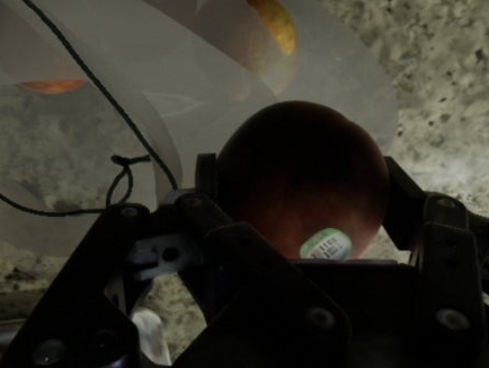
forward gap from the gripper tips along the tool axis to the yellow-orange fruit seen at (284, 33): 0.08 metres.
